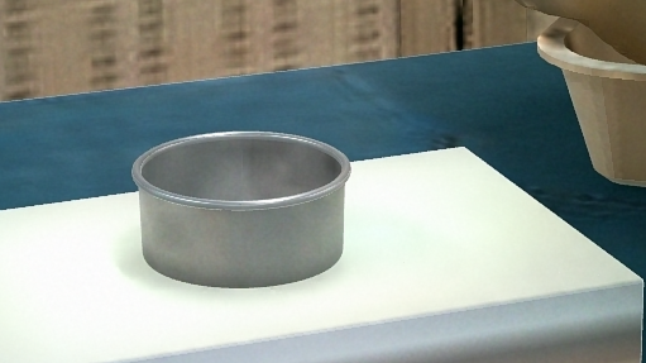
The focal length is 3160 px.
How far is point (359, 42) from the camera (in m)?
1.47
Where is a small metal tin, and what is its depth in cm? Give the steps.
Position in the image: (187, 184)
Opposite edges: (140, 209), (343, 209)
Size in the image = 343 - 140 = 203 px
Real size ≈ 4.7 cm
Distance = focal length × real size / size in the image = 3160 × 4.7 / 203 = 73.2 cm
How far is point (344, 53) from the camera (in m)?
1.47
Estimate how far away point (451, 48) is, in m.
1.47
